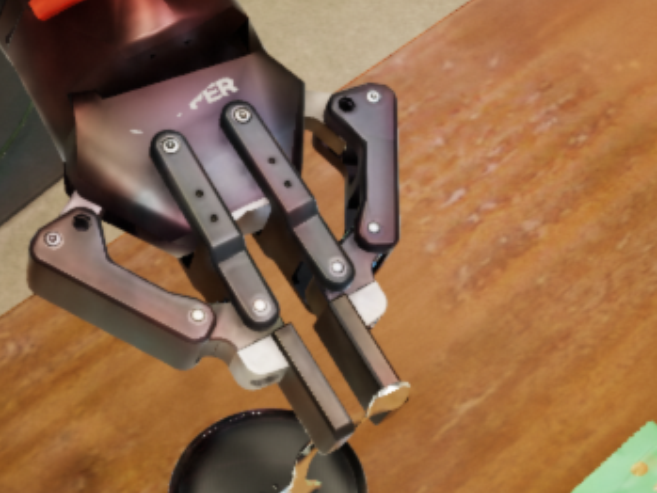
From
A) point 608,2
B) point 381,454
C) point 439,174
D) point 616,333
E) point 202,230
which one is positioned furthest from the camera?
point 608,2

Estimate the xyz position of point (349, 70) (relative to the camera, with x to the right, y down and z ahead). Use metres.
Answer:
(0.031, -0.267, 2.041)

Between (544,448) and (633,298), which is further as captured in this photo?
(633,298)

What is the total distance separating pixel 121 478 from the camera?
663 mm

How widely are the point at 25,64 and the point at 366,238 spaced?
0.119 meters

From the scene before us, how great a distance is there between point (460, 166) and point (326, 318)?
40.2 cm

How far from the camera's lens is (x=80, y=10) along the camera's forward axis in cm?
40.3

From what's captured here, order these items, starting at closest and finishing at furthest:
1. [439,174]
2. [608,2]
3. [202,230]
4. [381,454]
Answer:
[202,230], [381,454], [439,174], [608,2]

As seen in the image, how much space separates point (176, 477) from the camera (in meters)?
0.554

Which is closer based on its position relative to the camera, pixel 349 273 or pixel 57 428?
pixel 349 273

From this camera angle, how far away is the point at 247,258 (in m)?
0.402

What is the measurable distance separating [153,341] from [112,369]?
31.3 cm

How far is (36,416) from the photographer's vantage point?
0.685 meters

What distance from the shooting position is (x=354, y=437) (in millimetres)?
679

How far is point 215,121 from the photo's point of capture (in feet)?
1.380

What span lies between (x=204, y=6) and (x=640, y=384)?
38.2cm

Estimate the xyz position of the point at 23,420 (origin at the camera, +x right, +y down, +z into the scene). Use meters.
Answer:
(-0.156, 0.089, 0.684)

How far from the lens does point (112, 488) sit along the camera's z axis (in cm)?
65.9

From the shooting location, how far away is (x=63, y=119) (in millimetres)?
410

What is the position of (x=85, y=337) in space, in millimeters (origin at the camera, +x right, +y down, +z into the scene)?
(-130, 49, 717)

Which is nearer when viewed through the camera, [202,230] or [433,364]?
[202,230]

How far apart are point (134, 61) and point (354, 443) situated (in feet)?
1.058

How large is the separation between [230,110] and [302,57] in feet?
5.449
